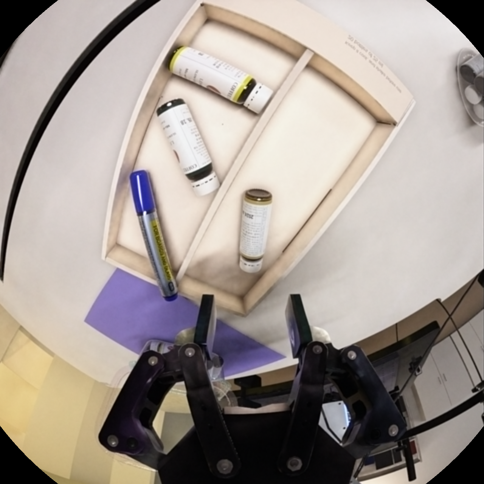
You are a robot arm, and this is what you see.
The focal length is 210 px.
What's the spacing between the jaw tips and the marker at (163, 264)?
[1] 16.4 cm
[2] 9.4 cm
2
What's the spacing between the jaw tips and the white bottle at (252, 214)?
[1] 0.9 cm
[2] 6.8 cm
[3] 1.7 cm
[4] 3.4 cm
2
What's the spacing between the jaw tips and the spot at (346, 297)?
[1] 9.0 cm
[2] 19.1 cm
2
